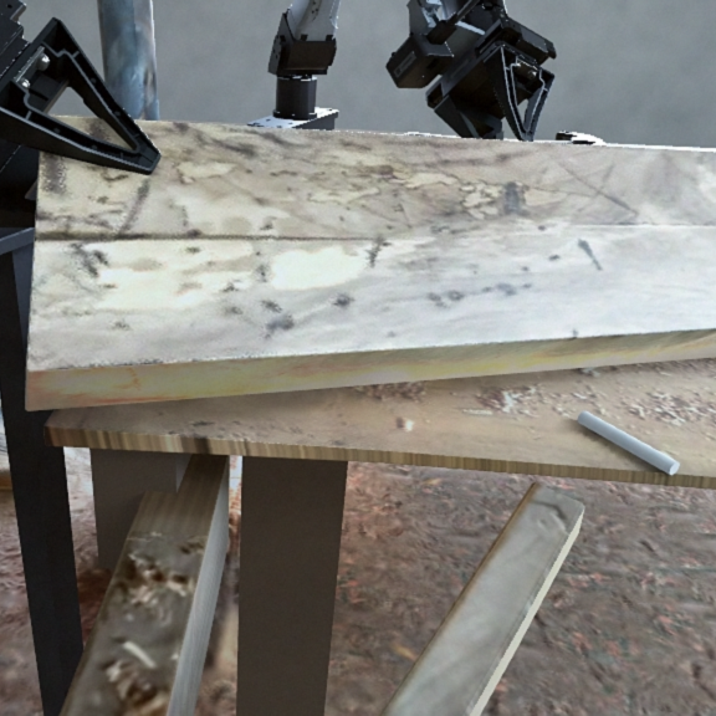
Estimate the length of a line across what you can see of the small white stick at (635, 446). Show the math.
True size ≈ 6.1 cm
Opposite edges: (579, 414), (677, 470)
Size in the image = √((677 - 579)² + (470 - 414)²) = 113 px
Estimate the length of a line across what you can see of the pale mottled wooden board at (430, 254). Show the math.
True size ≈ 14.3 cm
Opposite edges: (421, 135), (440, 379)
Size in the image = √((440 - 421)² + (379 - 135)²) = 245 px
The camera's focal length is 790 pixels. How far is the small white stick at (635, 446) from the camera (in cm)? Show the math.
Depth = focal length × true size / size in the image = 790 × 6.1 / 113 = 42.6 cm
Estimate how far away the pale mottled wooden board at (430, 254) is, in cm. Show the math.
Depth = focal length × true size / size in the image = 790 × 14.3 / 245 = 46.1 cm
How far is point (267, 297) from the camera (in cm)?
38.1
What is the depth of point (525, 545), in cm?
37.4
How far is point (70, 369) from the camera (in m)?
0.335
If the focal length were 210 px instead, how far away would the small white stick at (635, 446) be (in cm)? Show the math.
Depth = focal length × true size / size in the image = 210 × 6.1 / 113 = 11.3 cm
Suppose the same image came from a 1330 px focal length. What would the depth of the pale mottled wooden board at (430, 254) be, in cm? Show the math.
Depth = focal length × true size / size in the image = 1330 × 14.3 / 245 = 77.6 cm
